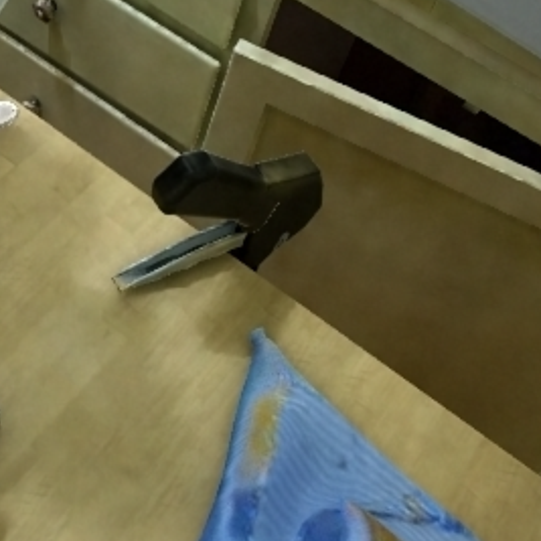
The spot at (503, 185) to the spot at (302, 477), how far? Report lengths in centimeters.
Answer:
47.9
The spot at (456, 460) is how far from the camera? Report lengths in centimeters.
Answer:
69.6
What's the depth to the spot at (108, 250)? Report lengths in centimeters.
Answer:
71.0
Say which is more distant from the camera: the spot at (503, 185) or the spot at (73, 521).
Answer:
spot at (503, 185)
